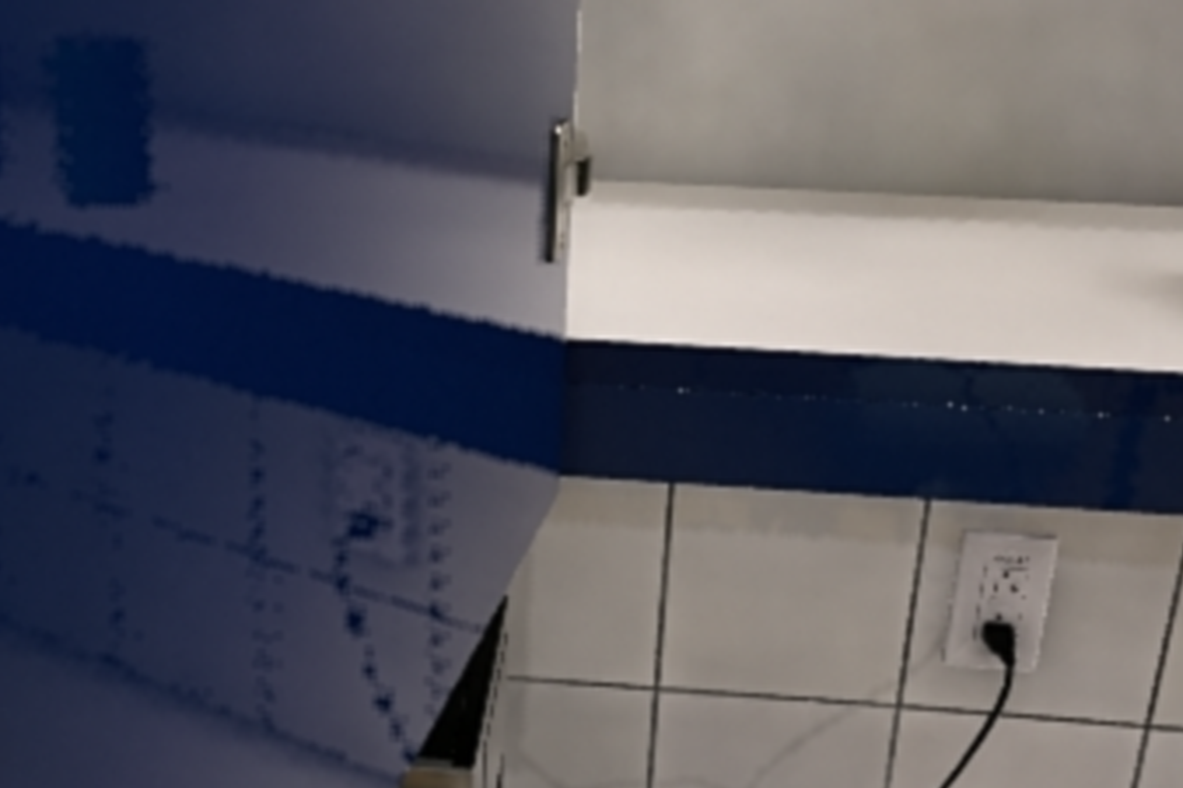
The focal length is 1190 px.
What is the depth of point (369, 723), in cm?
35.2
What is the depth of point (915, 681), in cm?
99.4
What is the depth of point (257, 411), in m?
0.260
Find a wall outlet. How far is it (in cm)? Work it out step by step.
Pixel: (1027, 565)
Endpoints: (952, 592), (1046, 607)
Size in pixels = √((1046 - 952)² + (607 - 592)²) = 95 px
Actual size ≈ 7.5 cm
Depth = focal length × actual size / size in pixels = 1190 × 7.5 / 95 = 93.9 cm
